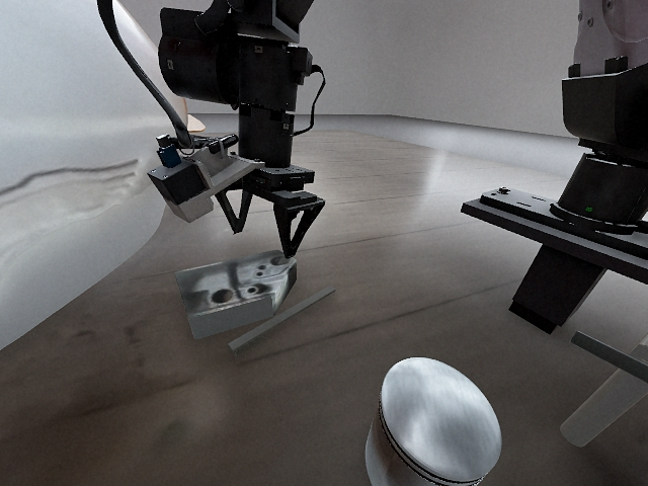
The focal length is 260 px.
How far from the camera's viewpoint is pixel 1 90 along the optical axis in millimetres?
175

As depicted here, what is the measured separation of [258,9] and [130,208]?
0.238 meters

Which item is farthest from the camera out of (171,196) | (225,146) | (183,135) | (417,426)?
(225,146)

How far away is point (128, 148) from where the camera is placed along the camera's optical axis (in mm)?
274

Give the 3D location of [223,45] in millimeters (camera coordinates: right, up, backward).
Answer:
(-92, 181, -235)

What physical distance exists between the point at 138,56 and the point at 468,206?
0.428 meters

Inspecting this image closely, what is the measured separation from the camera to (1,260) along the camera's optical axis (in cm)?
18.3

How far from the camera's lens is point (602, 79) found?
0.200 m

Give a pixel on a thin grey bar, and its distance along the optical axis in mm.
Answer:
(301, 307), 297 mm

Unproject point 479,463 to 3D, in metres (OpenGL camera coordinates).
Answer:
(0.075, -0.107, -0.124)

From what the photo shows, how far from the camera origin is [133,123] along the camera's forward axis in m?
0.276

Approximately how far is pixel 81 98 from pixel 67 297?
0.208 meters

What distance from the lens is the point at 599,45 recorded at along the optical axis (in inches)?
7.80

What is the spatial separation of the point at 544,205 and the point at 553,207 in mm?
26

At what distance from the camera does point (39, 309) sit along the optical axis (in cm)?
25.3

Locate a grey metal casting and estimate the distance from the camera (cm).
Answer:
(207,298), 27.4 cm

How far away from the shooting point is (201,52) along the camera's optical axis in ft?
0.768

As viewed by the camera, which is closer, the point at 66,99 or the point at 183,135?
the point at 183,135

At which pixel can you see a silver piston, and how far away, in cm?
(417, 437), 13.1 cm

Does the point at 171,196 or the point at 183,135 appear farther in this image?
the point at 171,196
